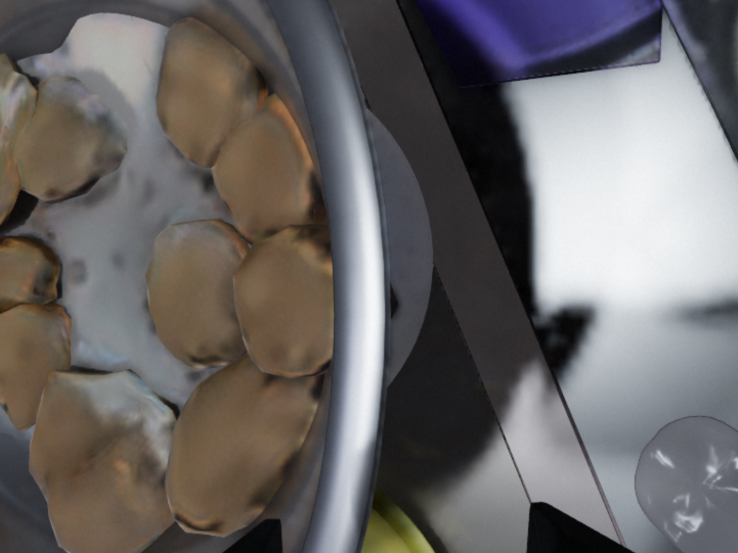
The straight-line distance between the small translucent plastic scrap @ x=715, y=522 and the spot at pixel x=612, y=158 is 8 in.
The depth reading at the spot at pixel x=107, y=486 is 11 in.
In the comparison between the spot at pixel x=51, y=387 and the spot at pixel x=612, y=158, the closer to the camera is the spot at pixel x=51, y=387.
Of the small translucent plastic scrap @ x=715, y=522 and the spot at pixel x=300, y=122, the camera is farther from the small translucent plastic scrap @ x=715, y=522.
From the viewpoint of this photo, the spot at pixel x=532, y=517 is 5 in away.
